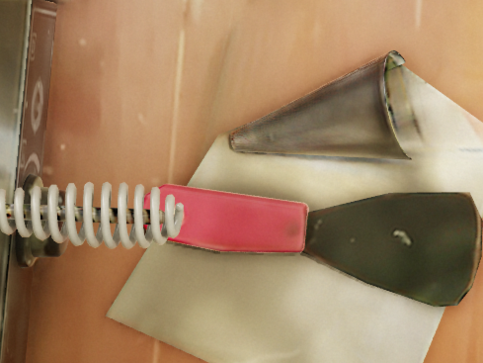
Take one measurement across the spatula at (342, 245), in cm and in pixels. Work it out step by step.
Physical size ≈ 18.3 cm
Endpoints: (172, 241), (481, 250)
Size in pixels = sqrt((481 - 172)^2 + (250 - 241)^2) = 309 px
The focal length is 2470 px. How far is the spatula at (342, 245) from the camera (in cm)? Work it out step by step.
Depth = focal length * physical size / size in pixels = 2470 * 18.3 / 309 = 146.3 cm
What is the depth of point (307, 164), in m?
1.476
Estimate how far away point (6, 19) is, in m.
1.391
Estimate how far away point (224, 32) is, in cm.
148.8
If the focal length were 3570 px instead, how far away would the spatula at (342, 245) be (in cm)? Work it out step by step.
Depth = focal length * physical size / size in pixels = 3570 * 18.3 / 309 = 211.4 cm
